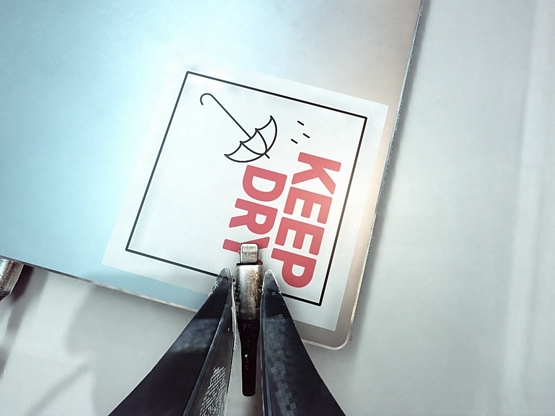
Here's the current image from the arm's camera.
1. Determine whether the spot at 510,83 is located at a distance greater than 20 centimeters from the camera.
No.
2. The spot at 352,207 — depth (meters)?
0.12 meters.
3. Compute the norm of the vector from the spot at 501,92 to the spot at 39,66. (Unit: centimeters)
21 centimeters.
